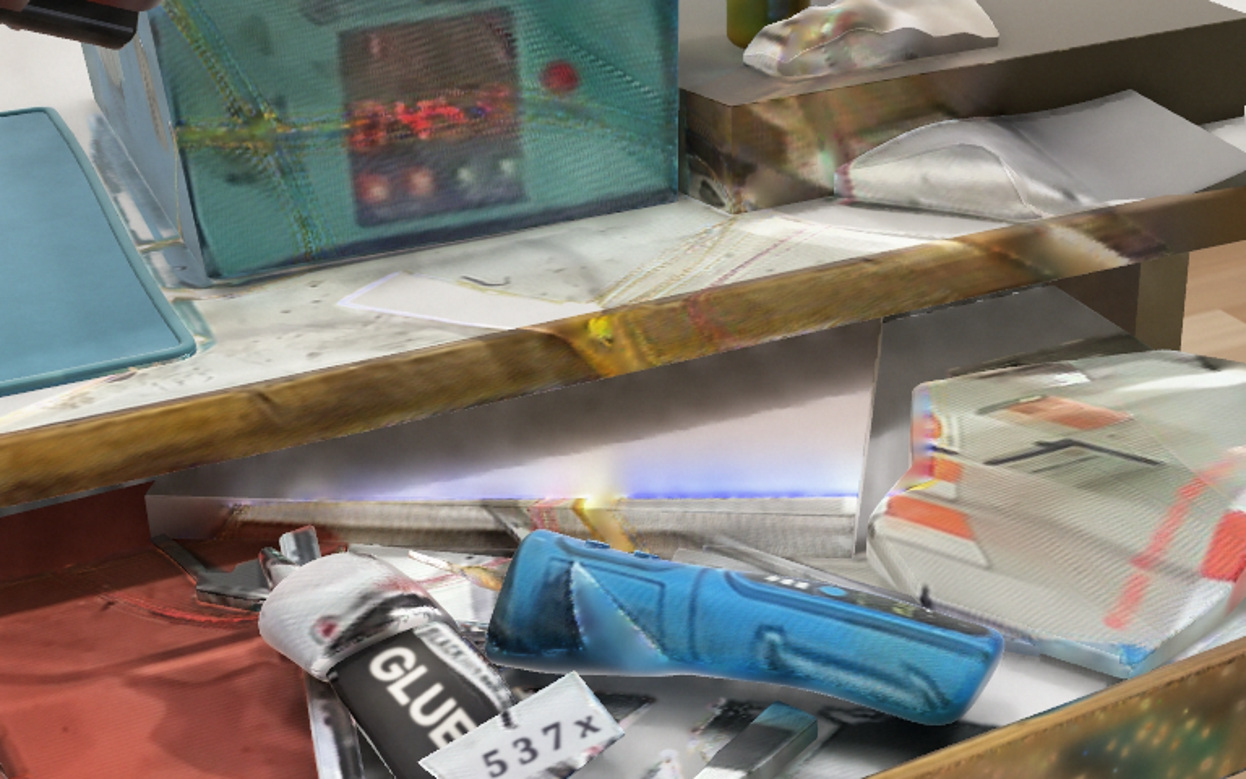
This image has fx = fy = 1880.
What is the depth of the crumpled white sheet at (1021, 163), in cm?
60.5
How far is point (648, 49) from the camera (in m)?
0.575
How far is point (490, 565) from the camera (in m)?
0.495
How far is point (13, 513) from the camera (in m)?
0.532
